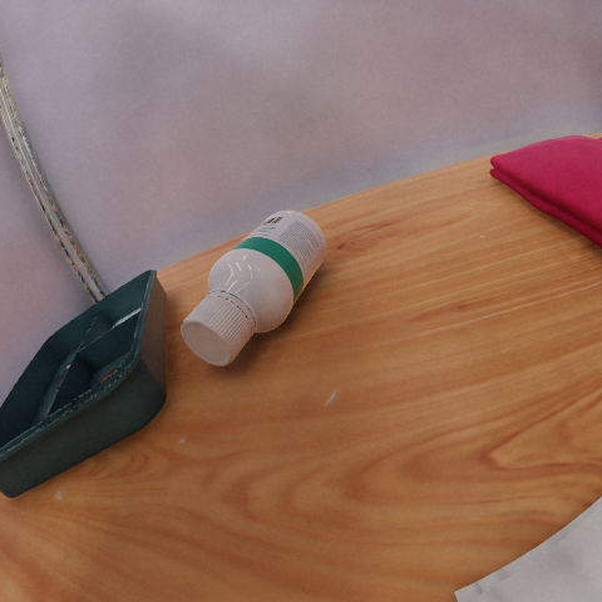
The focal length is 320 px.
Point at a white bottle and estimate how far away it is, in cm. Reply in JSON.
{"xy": [267, 290], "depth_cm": 14.3}
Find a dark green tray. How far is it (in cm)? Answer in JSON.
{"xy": [19, 464], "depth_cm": 10.9}
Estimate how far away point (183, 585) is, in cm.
6.2
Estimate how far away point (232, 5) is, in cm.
27.1
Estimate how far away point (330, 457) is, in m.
0.088
